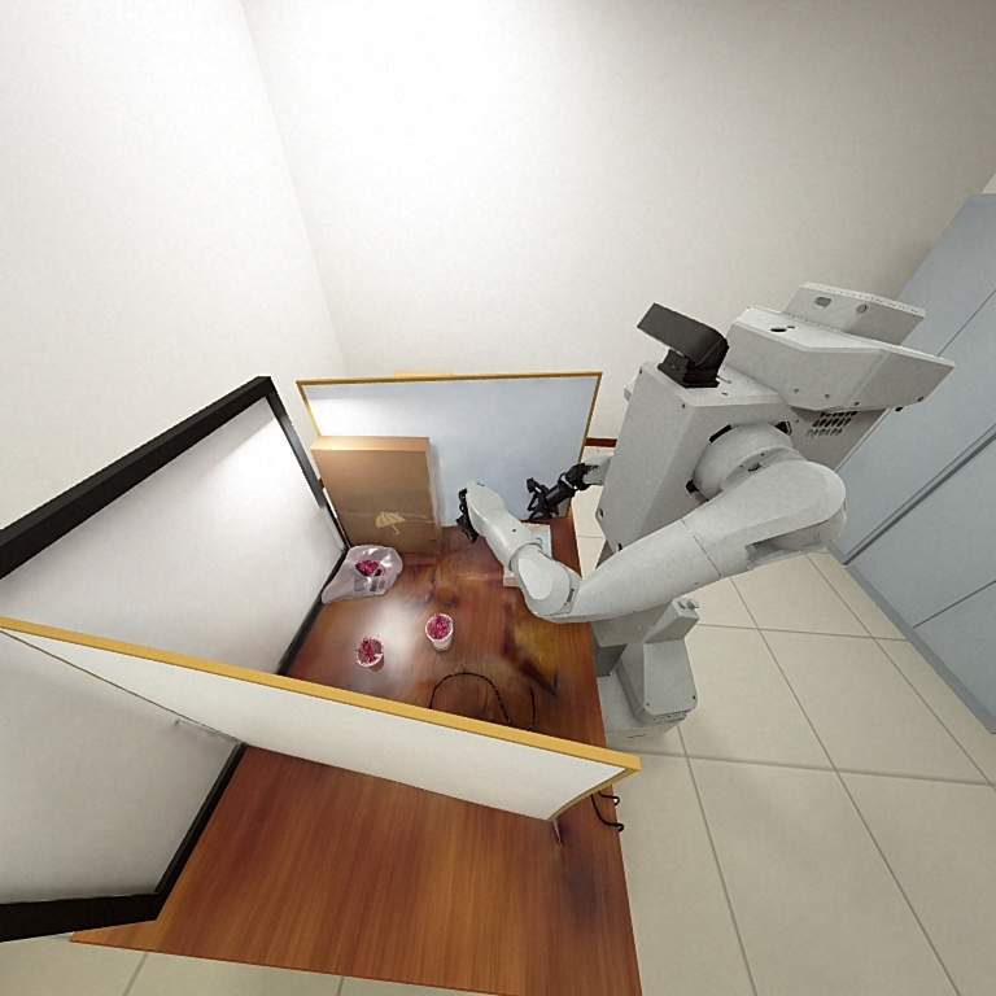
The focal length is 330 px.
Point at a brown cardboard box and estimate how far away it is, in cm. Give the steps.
Location: (385, 470)
Edges: (326, 494), (435, 494)
Apparent size = 435 - 326 = 109 px
Real size ≈ 33.0 cm
Depth = focal length * real size / apparent size = 330 * 33.0 / 109 = 99.9 cm
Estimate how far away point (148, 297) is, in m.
1.32
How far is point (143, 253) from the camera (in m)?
1.29
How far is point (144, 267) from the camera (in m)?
1.30
